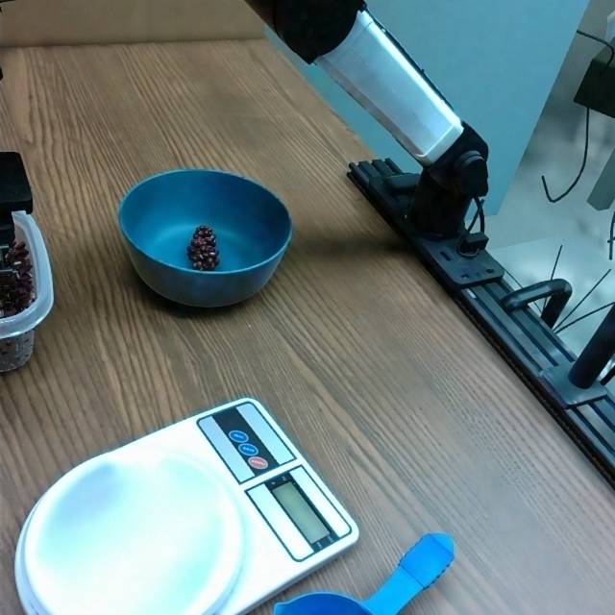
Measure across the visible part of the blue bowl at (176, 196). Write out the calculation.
Physical span ≈ 16.2 cm
Edge pixels: (124, 238), (289, 238)
Span in the image = 289 - 124 = 165 px
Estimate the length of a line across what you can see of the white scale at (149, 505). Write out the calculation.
Physical span ≈ 22.2 cm
Edge pixels: (19, 598), (316, 474)
Span in the image = √((316 - 19)² + (598 - 474)²) = 322 px
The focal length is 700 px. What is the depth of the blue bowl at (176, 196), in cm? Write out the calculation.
Distance from the camera = focal length · physical span / span in the image = 700 · 16.2 / 165 = 68.7 cm
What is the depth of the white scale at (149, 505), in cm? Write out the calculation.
Distance from the camera = focal length · physical span / span in the image = 700 · 22.2 / 322 = 48.3 cm
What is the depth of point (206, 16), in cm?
110.0
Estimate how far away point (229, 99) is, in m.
1.000
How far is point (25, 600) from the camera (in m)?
0.437
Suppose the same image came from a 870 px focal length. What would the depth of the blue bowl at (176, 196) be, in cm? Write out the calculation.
Distance from the camera = focal length · physical span / span in the image = 870 · 16.2 / 165 = 85.4 cm
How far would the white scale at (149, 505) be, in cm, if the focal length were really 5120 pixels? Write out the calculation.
Distance from the camera = focal length · physical span / span in the image = 5120 · 22.2 / 322 = 353.0 cm
